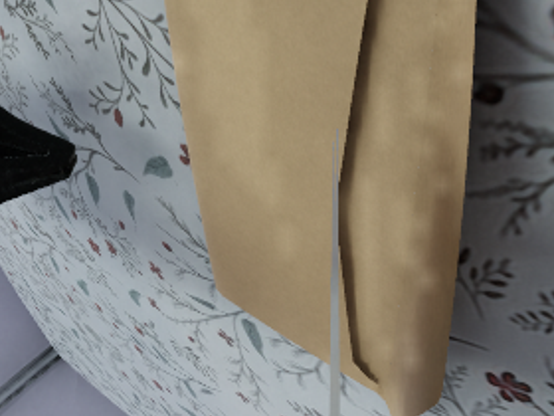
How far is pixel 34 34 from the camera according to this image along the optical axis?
0.995 feet

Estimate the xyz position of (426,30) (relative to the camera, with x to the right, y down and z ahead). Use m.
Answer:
(0.037, -0.044, 0.136)

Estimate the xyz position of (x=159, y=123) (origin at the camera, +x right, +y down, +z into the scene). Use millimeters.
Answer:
(-54, -38, 258)

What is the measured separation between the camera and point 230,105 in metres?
0.20

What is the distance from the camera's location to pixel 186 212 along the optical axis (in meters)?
0.29

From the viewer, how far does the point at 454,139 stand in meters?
0.13

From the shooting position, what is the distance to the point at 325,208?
200 millimetres

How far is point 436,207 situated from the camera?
15.1 centimetres

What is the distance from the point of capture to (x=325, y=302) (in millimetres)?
236

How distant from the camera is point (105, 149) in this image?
1.037ft

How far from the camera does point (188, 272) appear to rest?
0.33 m

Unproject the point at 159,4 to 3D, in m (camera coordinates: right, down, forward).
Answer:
(-0.046, -0.076, 0.209)
